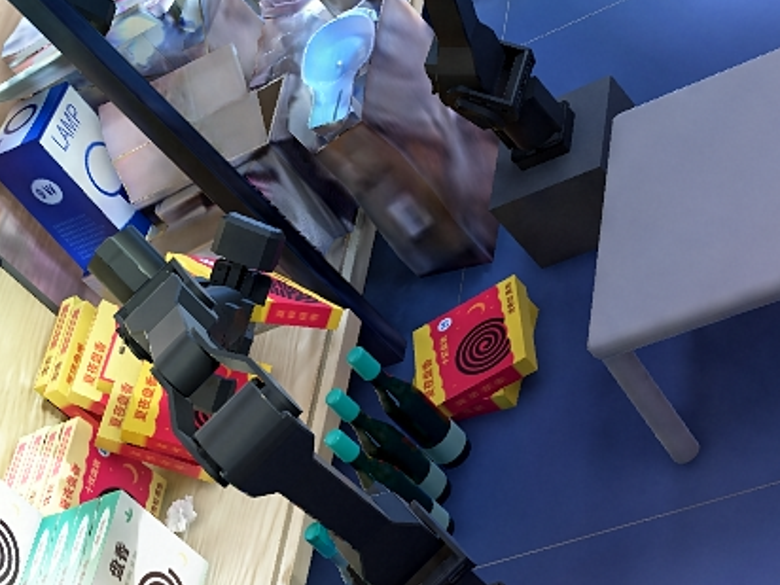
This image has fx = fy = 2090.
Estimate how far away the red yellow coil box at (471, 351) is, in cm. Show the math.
True size: about 13.9 cm
Edges: (416, 381), (529, 320)
Apparent size = sqrt((529 - 416)^2 + (381 - 320)^2) = 128 px
Distance = focal length * true size / apparent size = 2090 * 13.9 / 128 = 227.0 cm
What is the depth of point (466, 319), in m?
2.25
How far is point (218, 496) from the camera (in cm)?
221.8
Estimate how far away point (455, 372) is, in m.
2.20
